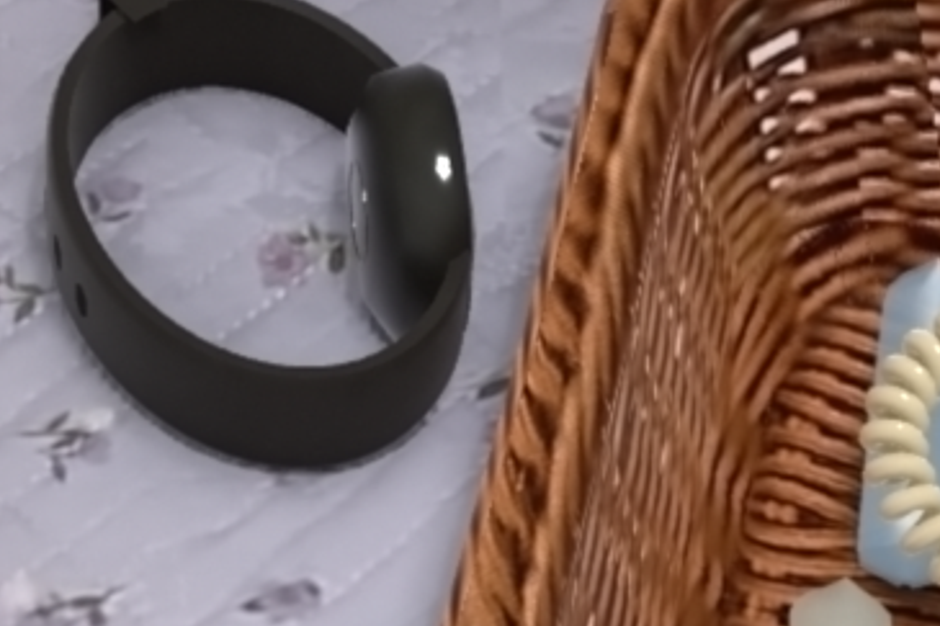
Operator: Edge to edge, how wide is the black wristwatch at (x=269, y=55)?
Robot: 7.2 cm.
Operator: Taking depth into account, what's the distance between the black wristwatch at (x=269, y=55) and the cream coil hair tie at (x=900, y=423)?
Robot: 12.6 cm.
